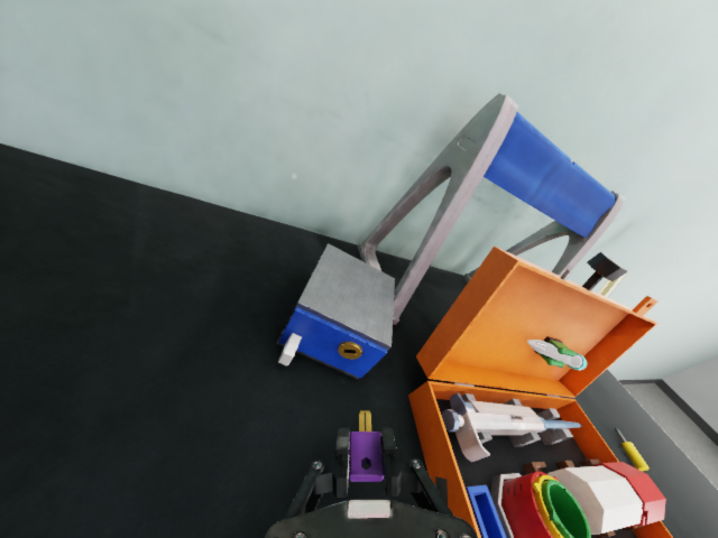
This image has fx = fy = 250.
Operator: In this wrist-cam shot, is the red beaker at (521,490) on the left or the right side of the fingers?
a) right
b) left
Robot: a
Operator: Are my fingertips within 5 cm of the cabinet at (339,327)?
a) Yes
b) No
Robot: b
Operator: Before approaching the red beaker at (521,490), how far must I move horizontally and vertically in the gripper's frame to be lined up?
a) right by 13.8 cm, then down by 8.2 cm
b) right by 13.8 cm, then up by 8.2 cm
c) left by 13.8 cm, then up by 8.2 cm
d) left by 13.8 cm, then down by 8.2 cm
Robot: a
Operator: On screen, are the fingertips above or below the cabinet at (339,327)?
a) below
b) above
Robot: a
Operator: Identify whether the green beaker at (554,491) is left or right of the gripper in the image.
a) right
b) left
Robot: a
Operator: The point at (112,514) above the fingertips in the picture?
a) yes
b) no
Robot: b
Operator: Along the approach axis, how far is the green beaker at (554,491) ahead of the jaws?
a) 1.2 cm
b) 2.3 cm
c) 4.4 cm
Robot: c
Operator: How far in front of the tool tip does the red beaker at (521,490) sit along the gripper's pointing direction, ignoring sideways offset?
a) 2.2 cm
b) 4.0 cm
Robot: b
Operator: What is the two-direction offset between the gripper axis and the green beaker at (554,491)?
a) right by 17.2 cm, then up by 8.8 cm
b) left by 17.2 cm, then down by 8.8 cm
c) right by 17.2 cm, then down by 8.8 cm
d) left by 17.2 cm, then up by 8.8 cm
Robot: c
